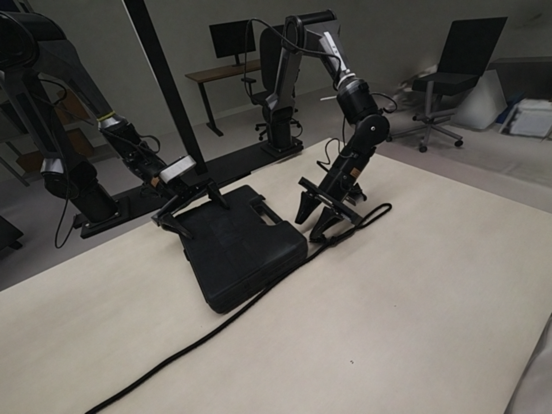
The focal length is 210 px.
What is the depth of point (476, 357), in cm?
30.1
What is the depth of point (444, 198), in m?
0.545
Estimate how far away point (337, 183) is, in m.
0.410
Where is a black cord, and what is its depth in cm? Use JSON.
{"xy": [159, 367], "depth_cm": 33.0}
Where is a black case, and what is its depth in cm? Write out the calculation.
Location: (221, 258)
Opposite edges: (192, 269), (276, 213)
Span in pixels = √((276 − 192)² + (269 − 213)²) = 101 px
Real span ≈ 21.6 cm
Distance = focal length × real span ÷ span in pixels = 210 × 21.6 ÷ 101 = 44.9 cm
